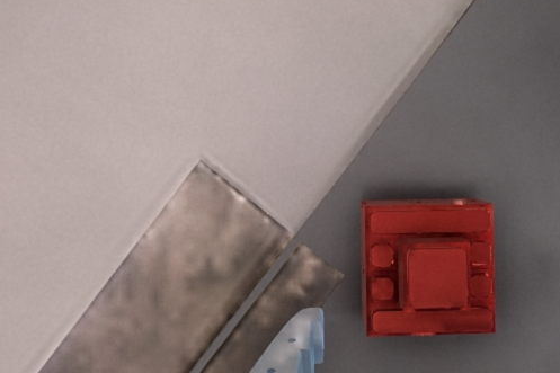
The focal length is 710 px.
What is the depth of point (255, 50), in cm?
19.7
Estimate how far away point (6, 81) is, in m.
0.193
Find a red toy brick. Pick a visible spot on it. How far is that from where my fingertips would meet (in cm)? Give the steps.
Where the fingertips would meet: at (384, 316), depth ≈ 16.4 cm
Red toy brick: at (433, 283), depth ≈ 16.2 cm
Ahead = object depth - fingertip depth = 16.2 - 16.4 = -0.2 cm
Right of the fingertips ≈ 1.1 cm
Down from the fingertips ≈ -0.8 cm
Distance = √(ahead² + right² + down²) = √((-0.2)² + 1.1² + (-0.8)²) = 1.4 cm
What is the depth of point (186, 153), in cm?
19.5
